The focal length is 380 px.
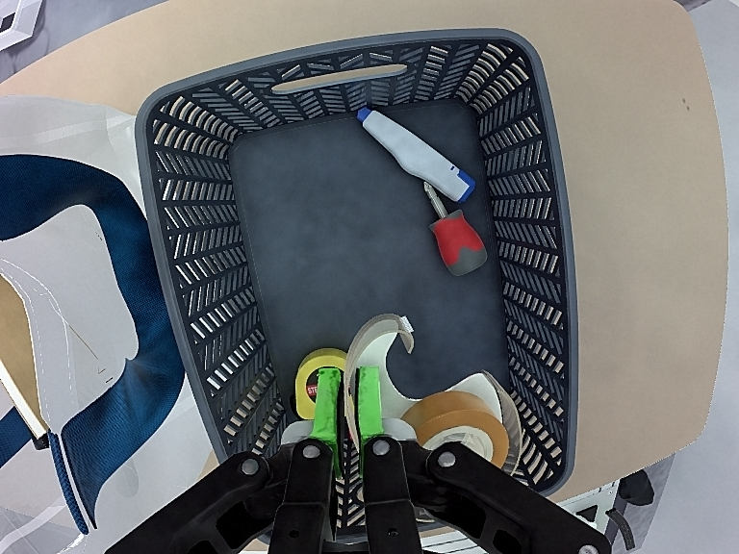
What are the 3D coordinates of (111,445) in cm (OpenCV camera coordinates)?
(-10.2, 6.7, 11.6)

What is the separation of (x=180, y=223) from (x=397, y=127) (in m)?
0.173

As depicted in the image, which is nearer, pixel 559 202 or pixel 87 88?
pixel 559 202

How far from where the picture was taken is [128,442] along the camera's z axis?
13.0 centimetres

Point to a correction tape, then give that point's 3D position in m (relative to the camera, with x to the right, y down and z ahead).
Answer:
[453,186], at (0.065, -0.070, 0.284)

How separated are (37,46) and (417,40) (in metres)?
1.911

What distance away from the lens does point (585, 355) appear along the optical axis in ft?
1.099

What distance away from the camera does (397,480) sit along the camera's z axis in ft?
0.294

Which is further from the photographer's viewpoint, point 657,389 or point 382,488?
point 657,389

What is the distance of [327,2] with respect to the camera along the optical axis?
27.3cm

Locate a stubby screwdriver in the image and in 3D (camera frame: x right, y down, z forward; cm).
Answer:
(461,261), at (6.8, -1.2, 27.5)

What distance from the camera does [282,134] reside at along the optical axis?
289 millimetres

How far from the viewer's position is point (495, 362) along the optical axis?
1.075ft

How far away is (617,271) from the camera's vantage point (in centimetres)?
32.3

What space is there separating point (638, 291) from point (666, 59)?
0.900ft

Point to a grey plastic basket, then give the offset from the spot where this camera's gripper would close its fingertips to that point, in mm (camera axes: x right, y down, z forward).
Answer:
(377, 247), offset (14, -69, 159)

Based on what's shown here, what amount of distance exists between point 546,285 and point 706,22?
181.5cm

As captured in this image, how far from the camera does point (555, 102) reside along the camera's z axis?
29.6 centimetres

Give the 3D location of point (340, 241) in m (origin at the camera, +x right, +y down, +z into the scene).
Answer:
(-0.024, -0.028, 0.305)
